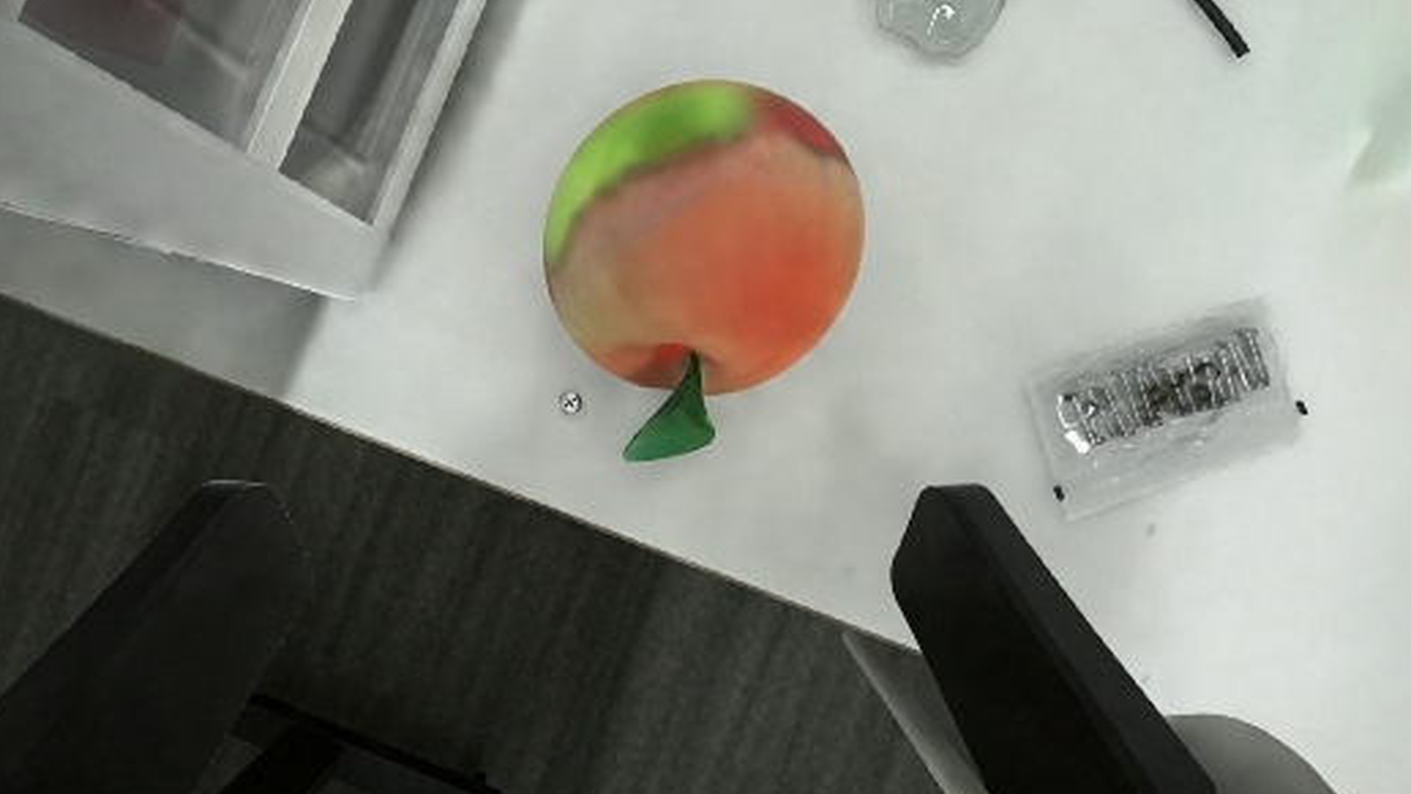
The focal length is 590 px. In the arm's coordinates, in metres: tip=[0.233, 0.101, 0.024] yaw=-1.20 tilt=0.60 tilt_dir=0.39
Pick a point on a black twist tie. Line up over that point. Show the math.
Black twist tie: pixel (1221, 23)
Where the gripper would land: (626, 423)
Offset right in the picture ≈ 0.181 m
Offset up in the picture ≈ 0.122 m
Picture right, in the arm's axes = (cos(yaw), sin(yaw)) = (cos(-1.20), sin(-1.20)) = (0.362, -0.932)
Picture up, in the arm's axes = (-sin(yaw), cos(yaw)) = (0.932, 0.362)
Move = offset right * picture right + offset up * picture up = 0.181 * (0.362, -0.932) + 0.122 * (0.932, 0.362) = (0.179, -0.125) m
New position = tip + move = (0.233, 0.101) + (0.179, -0.125) = (0.412, -0.024) m
Distance to move = sqrt(0.179^2 + (-0.125)^2) = 0.218 m
Lined up before the move (within 0.02 m)? 0.218 >= 0.02, so no
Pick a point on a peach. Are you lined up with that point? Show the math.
Peach: pixel (719, 192)
Where the gripper would land: (626, 423)
Offset right in the picture ≈ 0.021 m
Offset up in the picture ≈ 0.048 m
Picture right, in the arm's axes = (cos(yaw), sin(yaw)) = (cos(-1.20), sin(-1.20)) = (0.362, -0.932)
Picture up, in the arm's axes = (-sin(yaw), cos(yaw)) = (0.932, 0.362)
Move = offset right * picture right + offset up * picture up = 0.021 * (0.362, -0.932) + 0.048 * (0.932, 0.362) = (0.052, -0.002) m
New position = tip + move = (0.233, 0.101) + (0.052, -0.002) = (0.285, 0.099) m
Distance to move = sqrt(0.052^2 + (-0.002)^2) = 0.052 m
Lined up (within 0.02 m)? 0.052 >= 0.02, so no
